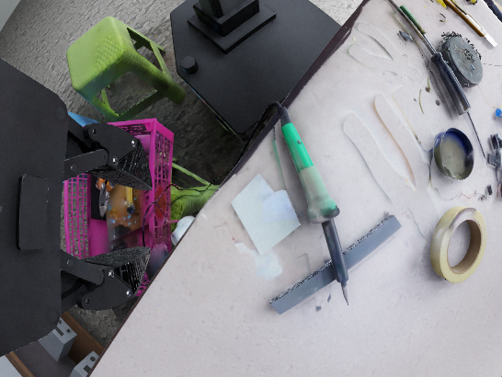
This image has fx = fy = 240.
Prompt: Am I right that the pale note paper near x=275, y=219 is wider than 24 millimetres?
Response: Yes

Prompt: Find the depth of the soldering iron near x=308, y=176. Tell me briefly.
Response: Around 227 millimetres.

